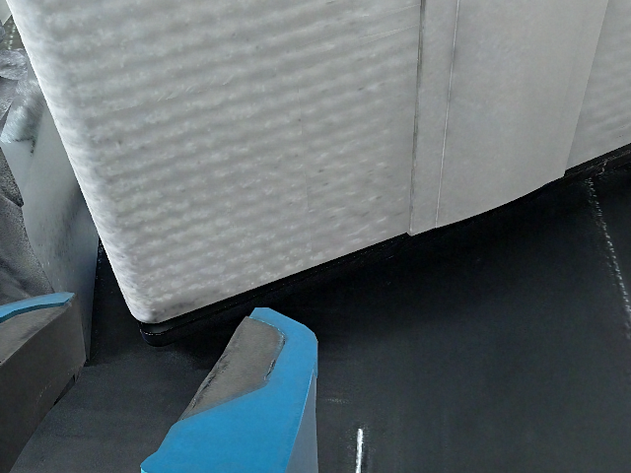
Tell me how to nudge the arm so it's aiming right at point (x=118, y=43). Use cm. Use signs: + is right and up. -> (-1.7, 8.2)
Robot self-check: advance 2 cm in gripper direction; still short of point (x=216, y=117)? -> yes
What's the straight-line gap from fingertip to point (x=342, y=106), in cm? -> 10.1
